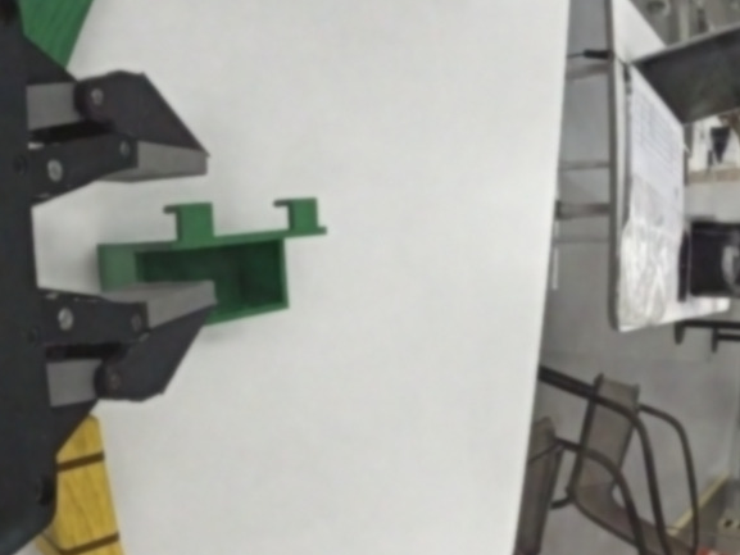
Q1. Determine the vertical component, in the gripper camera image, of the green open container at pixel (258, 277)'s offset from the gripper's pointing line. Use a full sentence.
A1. According to the wrist camera, the green open container at pixel (258, 277) sits relative to the claw's center line at 2.2 cm down.

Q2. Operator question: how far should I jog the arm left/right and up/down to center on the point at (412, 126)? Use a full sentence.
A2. You point straight at the point at (412, 126) after moving 4.6 cm to the right and 5.0 cm up.

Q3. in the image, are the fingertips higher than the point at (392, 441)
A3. Yes.

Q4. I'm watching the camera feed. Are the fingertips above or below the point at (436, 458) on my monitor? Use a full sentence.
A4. In the image, the fingertips are above the point at (436, 458).

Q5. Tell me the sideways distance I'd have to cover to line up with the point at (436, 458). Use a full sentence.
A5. I need to move sideways to line up with the point at (436, 458), and the move is 5.8 cm to the right.

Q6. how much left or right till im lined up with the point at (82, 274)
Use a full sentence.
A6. The sideways correction needed to align the end effector with the point at (82, 274) is 4.8 cm to the left.

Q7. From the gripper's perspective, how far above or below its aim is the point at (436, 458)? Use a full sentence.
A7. In gripper coordinates, the vertical delta from the gripper's pointing axis to the point at (436, 458) is 14.8 cm down.

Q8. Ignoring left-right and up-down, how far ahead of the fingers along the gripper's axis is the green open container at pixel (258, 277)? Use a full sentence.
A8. Projected onto the approach axis, the distance from the fingertips to the green open container at pixel (258, 277) comes to 7.1 cm.

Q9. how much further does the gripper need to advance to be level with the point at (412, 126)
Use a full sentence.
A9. Projected onto the approach axis, the distance from the fingertips to the point at (412, 126) comes to 18.8 cm.

